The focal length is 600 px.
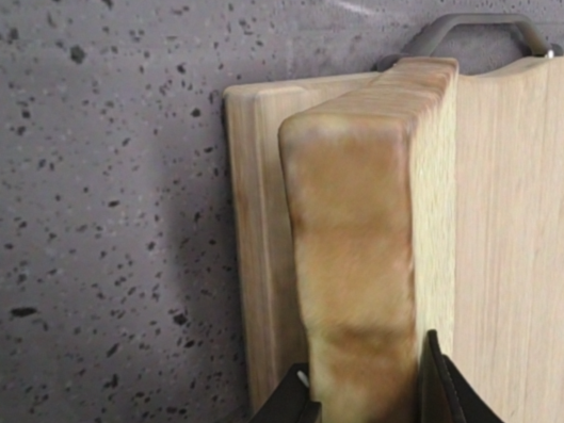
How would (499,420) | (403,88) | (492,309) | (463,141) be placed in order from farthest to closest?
(492,309) → (463,141) → (403,88) → (499,420)

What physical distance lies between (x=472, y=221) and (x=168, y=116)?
0.405 feet

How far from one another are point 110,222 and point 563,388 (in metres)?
0.28

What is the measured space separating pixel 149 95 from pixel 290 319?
69 mm

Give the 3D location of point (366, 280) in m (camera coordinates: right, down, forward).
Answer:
(0.013, 0.010, 0.089)

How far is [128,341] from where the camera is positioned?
16.0 centimetres

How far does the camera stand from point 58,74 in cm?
13.7

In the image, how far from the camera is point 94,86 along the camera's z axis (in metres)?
0.14

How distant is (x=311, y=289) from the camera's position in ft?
0.30

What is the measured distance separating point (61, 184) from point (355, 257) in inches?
3.16

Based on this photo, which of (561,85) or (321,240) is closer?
(321,240)

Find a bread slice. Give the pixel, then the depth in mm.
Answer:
(345, 151), 80 mm

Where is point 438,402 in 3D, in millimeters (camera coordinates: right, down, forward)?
(24, 30, 90)

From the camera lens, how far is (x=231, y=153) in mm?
163

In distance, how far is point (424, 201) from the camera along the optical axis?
0.10 meters

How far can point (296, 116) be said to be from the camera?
0.272ft

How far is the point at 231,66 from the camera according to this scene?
0.16m

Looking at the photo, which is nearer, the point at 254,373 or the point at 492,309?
the point at 254,373
